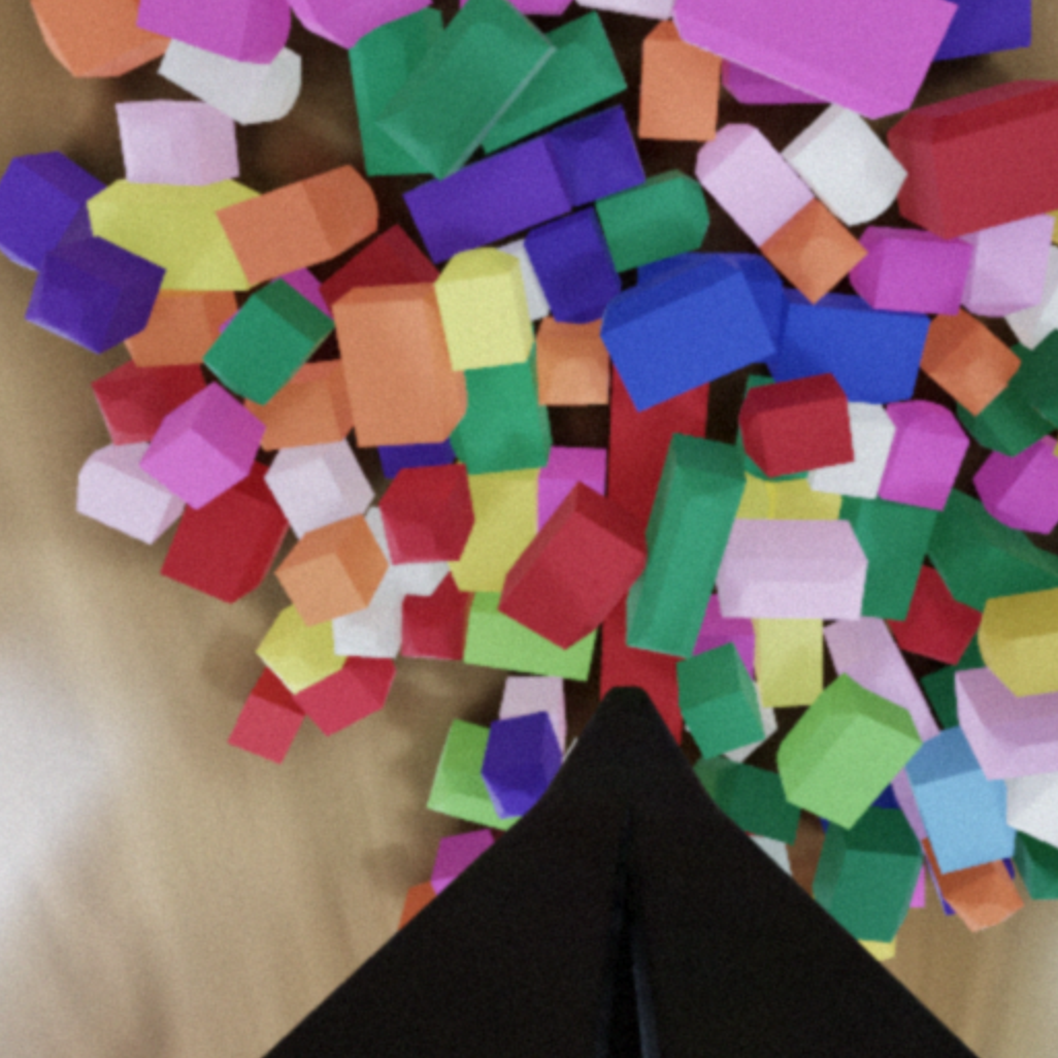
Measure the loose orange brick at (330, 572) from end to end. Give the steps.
Real size ≈ 1.2 cm
Opposite edges: (289, 595), (379, 546)
Size in the image = √((379 − 289)² + (595 − 546)²) = 102 px
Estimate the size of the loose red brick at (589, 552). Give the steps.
Real size ≈ 1.8 cm
Opposite edges: (530, 630), (623, 509)
Size in the image = √((623 − 530)² + (630 − 509)²) = 153 px
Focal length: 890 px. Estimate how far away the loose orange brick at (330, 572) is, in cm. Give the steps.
Depth = focal length × real size / size in the image = 890 × 1.2 / 102 = 10.5 cm
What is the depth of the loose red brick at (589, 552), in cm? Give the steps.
Depth = focal length × real size / size in the image = 890 × 1.8 / 153 = 10.5 cm
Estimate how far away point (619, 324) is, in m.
0.093
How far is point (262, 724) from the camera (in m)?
0.122
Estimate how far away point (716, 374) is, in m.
0.095
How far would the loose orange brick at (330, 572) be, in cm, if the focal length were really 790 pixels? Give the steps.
Depth = focal length × real size / size in the image = 790 × 1.2 / 102 = 9.3 cm
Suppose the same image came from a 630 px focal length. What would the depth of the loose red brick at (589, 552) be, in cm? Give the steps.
Depth = focal length × real size / size in the image = 630 × 1.8 / 153 = 7.4 cm
